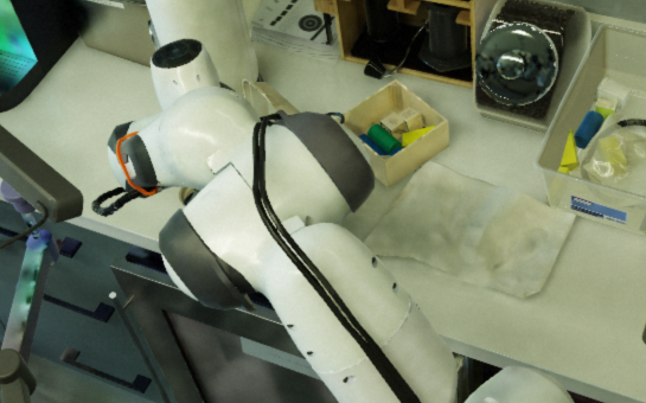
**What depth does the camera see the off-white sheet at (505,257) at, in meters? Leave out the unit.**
1.62

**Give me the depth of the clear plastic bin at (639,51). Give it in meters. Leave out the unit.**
1.74

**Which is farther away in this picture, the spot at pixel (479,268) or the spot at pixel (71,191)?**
spot at pixel (479,268)

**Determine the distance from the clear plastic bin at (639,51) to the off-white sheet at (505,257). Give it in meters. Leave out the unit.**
0.42

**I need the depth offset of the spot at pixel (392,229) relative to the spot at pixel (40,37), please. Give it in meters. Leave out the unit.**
-0.28

